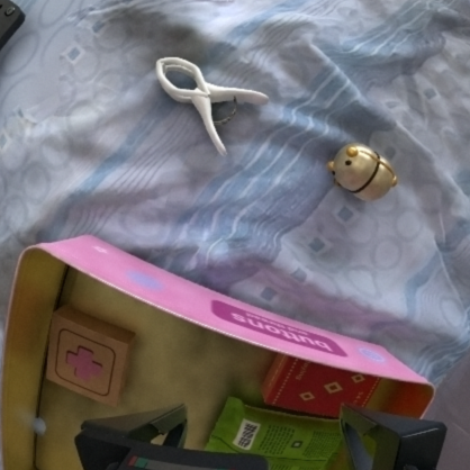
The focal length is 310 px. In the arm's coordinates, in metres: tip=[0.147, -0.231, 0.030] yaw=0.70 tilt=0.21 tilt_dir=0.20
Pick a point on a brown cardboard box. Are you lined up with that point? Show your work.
Brown cardboard box: pixel (80, 341)
Where the gripper would land: (250, 369)
Error right in the image ~ -0.120 m
Error up in the image ~ 0.032 m
Image right, in the arm's axes = (cos(yaw), sin(yaw)) = (cos(0.70), sin(0.70)) = (0.765, 0.644)
Image up, in the arm's axes = (-sin(yaw), cos(yaw)) = (-0.644, 0.765)
Move = error right * image right + error up * image up = -0.120 * (0.765, 0.644) + 0.032 * (-0.644, 0.765) = (-0.112, -0.053) m
Goal = tip + move = (0.147, -0.231) + (-0.112, -0.053) = (0.035, -0.284) m
Distance to move = sqrt((-0.112)**2 + (-0.053)**2) = 0.124 m
Lined up (within 0.02 m)? 0.124 >= 0.02, so no
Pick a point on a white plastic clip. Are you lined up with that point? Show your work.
White plastic clip: pixel (204, 95)
Where the gripper would land: (250, 369)
Error right in the image ~ -0.033 m
Error up in the image ~ 0.198 m
Image right, in the arm's axes = (cos(yaw), sin(yaw)) = (cos(0.70), sin(0.70)) = (0.765, 0.644)
Image up, in the arm's axes = (-sin(yaw), cos(yaw)) = (-0.644, 0.765)
Move = error right * image right + error up * image up = -0.033 * (0.765, 0.644) + 0.198 * (-0.644, 0.765) = (-0.153, 0.130) m
Goal = tip + move = (0.147, -0.231) + (-0.153, 0.130) = (-0.006, -0.101) m
Distance to move = sqrt((-0.153)**2 + 0.130**2) = 0.201 m
Lined up (within 0.02 m)? 0.201 >= 0.02, so no
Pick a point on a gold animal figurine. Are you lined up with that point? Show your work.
Gold animal figurine: pixel (350, 165)
Where the gripper would land: (250, 369)
Error right in the image ~ 0.062 m
Error up in the image ~ 0.150 m
Image right, in the arm's axes = (cos(yaw), sin(yaw)) = (cos(0.70), sin(0.70)) = (0.765, 0.644)
Image up, in the arm's axes = (-sin(yaw), cos(yaw)) = (-0.644, 0.765)
Move = error right * image right + error up * image up = 0.062 * (0.765, 0.644) + 0.150 * (-0.644, 0.765) = (-0.049, 0.155) m
Goal = tip + move = (0.147, -0.231) + (-0.049, 0.155) = (0.098, -0.076) m
Distance to move = sqrt((-0.049)**2 + 0.155**2) = 0.163 m
Lined up (within 0.02 m)? 0.163 >= 0.02, so no
